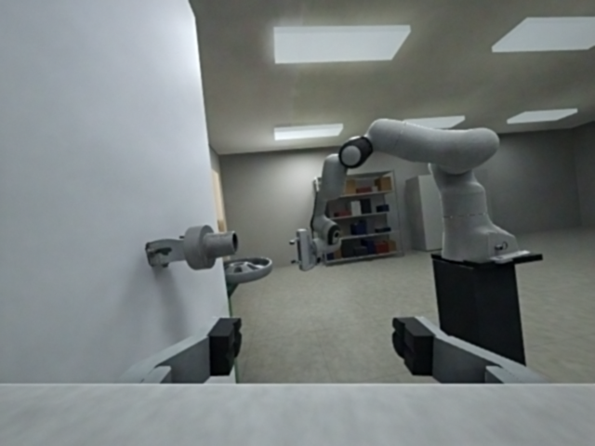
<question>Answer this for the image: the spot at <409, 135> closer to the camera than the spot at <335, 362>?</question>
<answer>yes</answer>
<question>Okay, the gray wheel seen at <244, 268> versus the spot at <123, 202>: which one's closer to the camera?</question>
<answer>the spot at <123, 202></answer>
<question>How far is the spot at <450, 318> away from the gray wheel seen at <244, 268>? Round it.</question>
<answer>30 inches</answer>
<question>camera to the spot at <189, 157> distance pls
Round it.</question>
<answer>17 inches</answer>
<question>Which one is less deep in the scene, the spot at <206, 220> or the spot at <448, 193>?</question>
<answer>the spot at <206, 220></answer>
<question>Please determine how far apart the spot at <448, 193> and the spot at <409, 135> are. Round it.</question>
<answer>9 inches</answer>
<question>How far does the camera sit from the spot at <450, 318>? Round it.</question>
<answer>25 inches</answer>
